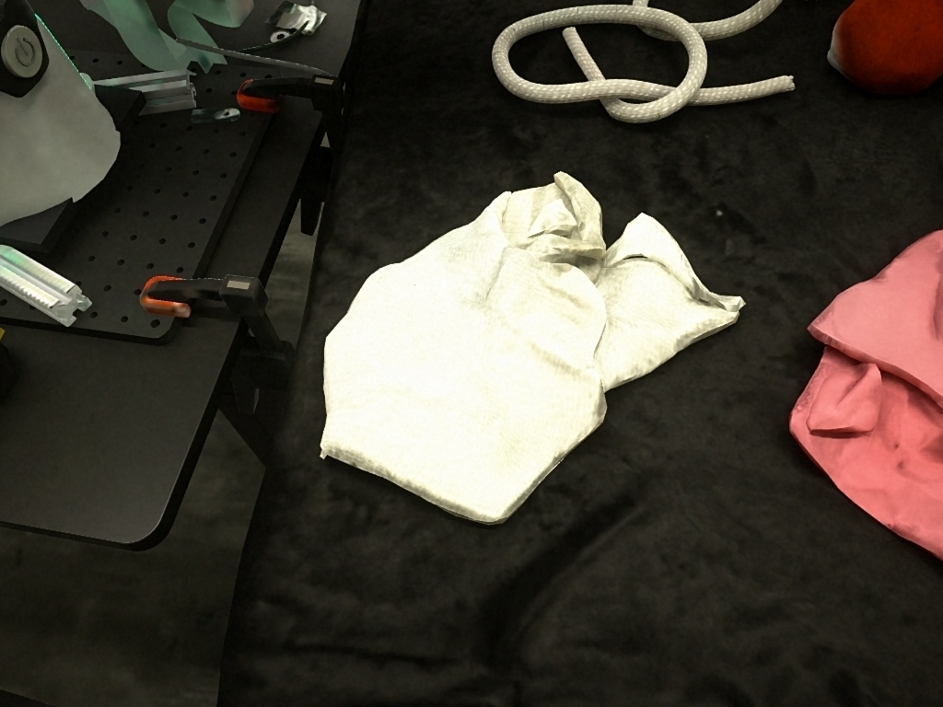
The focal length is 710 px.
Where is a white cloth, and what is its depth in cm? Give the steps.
Position in the image: (496, 402)
Edges: (357, 467), (648, 216)
Size in pixels = sqrt((648 - 357)**2 + (467 - 216)**2) = 384 px
Actual size ~ 22.3 cm
Depth = focal length * actual size / size in pixels = 710 * 22.3 / 384 = 41.2 cm
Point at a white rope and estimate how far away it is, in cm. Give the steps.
Position in the image: (579, 15)
Edges: (500, 34), (772, 94)
Size in pixels = sqrt((772 - 500)**2 + (94 - 34)**2) = 279 px
Actual size ~ 21.3 cm
Depth = focal length * actual size / size in pixels = 710 * 21.3 / 279 = 54.2 cm
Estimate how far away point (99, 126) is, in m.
0.573
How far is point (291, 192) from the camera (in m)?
0.624
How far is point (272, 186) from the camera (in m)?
0.628
